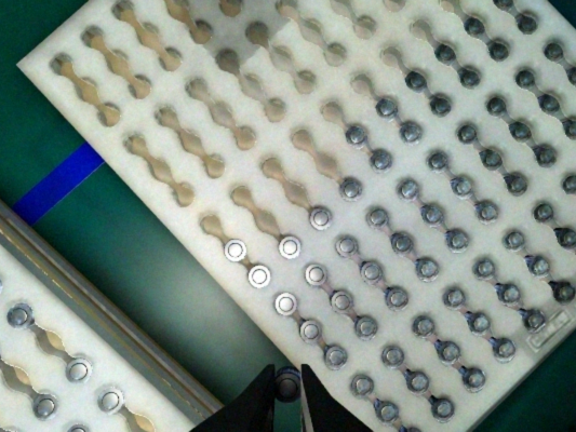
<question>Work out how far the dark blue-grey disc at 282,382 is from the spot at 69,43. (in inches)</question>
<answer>8 in</answer>
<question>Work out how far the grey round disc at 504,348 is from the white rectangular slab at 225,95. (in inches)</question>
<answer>8 in</answer>
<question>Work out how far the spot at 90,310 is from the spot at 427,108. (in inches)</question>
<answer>8 in</answer>
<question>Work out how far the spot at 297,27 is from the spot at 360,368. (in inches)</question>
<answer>7 in</answer>
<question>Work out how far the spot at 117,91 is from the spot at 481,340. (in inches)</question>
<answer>9 in</answer>
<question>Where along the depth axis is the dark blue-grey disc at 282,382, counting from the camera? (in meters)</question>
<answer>0.11 m</answer>
